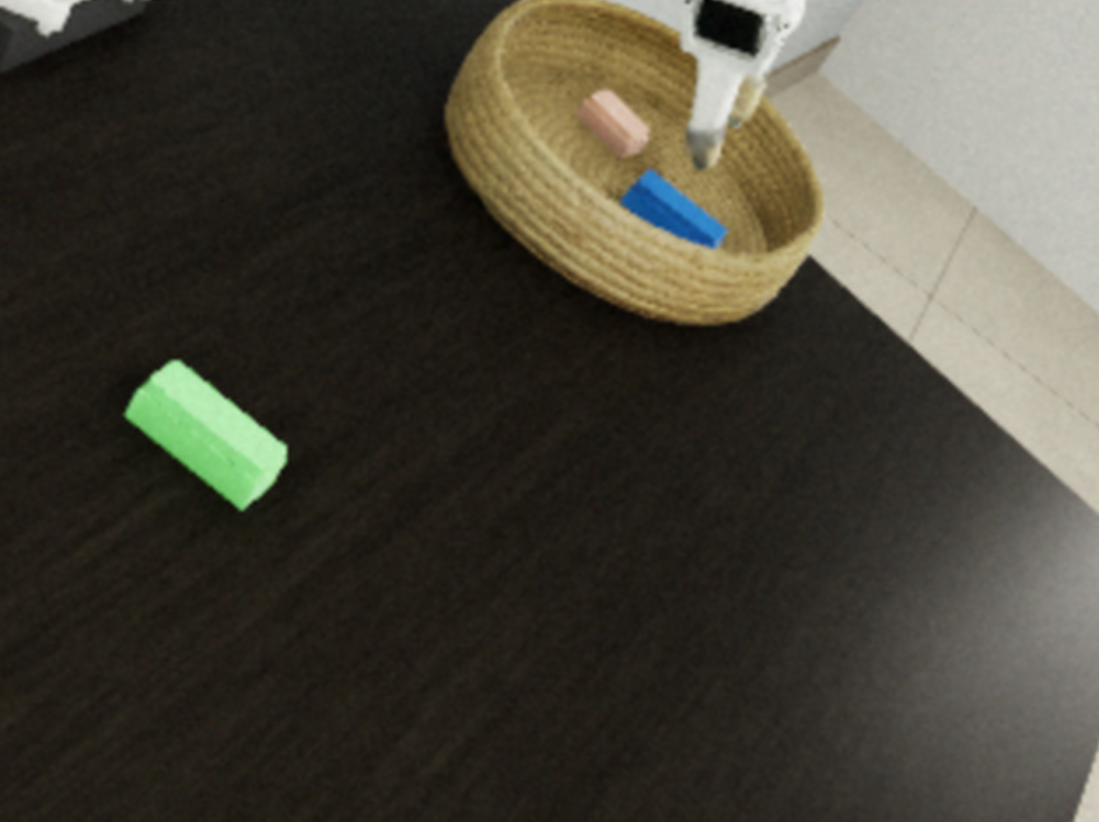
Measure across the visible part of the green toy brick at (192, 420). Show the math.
Real size ~ 5.6 cm
Opposite edges: (147, 384), (269, 482)
Size in the image = sqrt((269 - 147)**2 + (482 - 384)**2) = 156 px
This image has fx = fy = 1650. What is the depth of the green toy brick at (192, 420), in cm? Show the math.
Depth = focal length * real size / size in the image = 1650 * 5.6 / 156 = 59.2 cm
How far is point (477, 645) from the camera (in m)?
0.621
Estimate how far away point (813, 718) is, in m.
0.694
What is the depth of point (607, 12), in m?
0.940
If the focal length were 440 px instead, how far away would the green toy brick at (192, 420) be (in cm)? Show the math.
Depth = focal length * real size / size in the image = 440 * 5.6 / 156 = 15.8 cm
